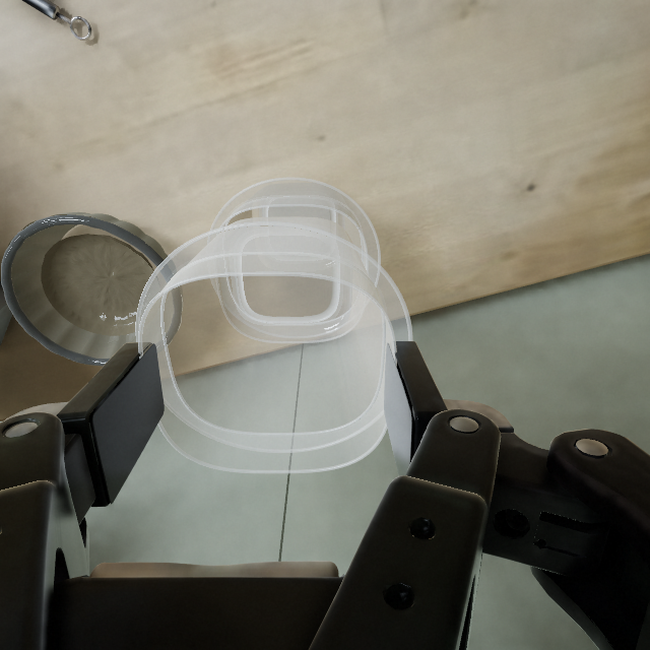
Tell me which of the small dish at [77, 277] and the thin metal utensil at [47, 5] sits nearer to the lens. Use a full sentence.
Between the small dish at [77, 277] and the thin metal utensil at [47, 5], the lens is nearest to the thin metal utensil.
Tell me which of the spot at [539, 209] and the translucent plastic container at [238, 294] sits nearer to the lens. Use a full sentence.
Between the spot at [539, 209] and the translucent plastic container at [238, 294], the lens is nearest to the translucent plastic container at [238, 294].
Tell me which of the spot at [75, 564] and the spot at [134, 396] sits nearer to the lens. Use a full sentence.
Between the spot at [75, 564] and the spot at [134, 396], the lens is nearest to the spot at [75, 564].
Tell me which of the spot at [574, 542] and the spot at [528, 250] sits nearer to the lens. Use a full sentence.
Between the spot at [574, 542] and the spot at [528, 250], the lens is nearest to the spot at [574, 542].
Tell me which of the spot at [649, 199] and the spot at [436, 466] sits nearer to the lens. Use a full sentence.
Between the spot at [649, 199] and the spot at [436, 466], the lens is nearest to the spot at [436, 466].
Let me check the distance from the thin metal utensil at [47, 5] to the translucent plastic container at [238, 294]. [centimetres] Reply in plain English.
Straight-line distance, the thin metal utensil at [47, 5] to the translucent plastic container at [238, 294]: 14.6 cm.
